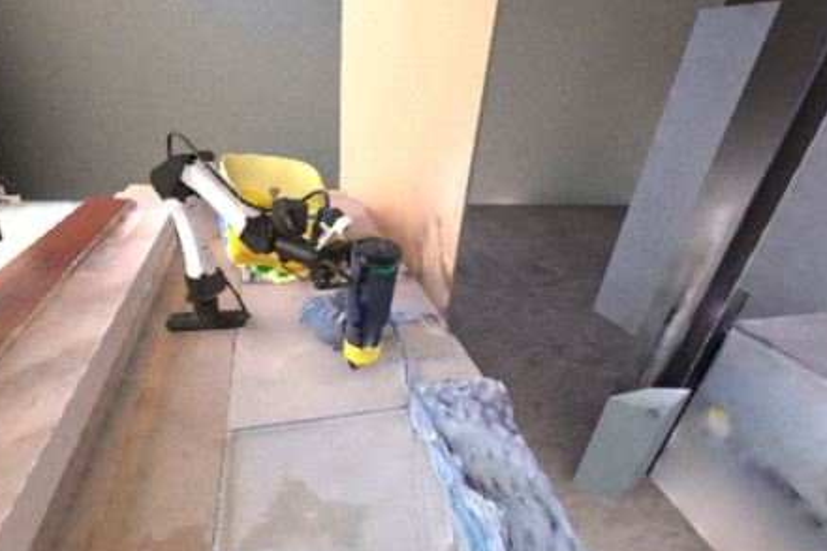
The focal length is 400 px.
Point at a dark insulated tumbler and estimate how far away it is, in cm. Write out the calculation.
Pixel: (365, 330)
Edge pixels: (346, 308), (389, 316)
Apparent size = √((389 - 346)² + (316 - 308)²) = 44 px
Physical size ≈ 8.9 cm
Distance = focal length · physical size / apparent size = 400 · 8.9 / 44 = 80.9 cm
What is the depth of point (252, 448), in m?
0.765
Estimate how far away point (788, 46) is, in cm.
113.0
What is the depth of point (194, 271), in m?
0.984
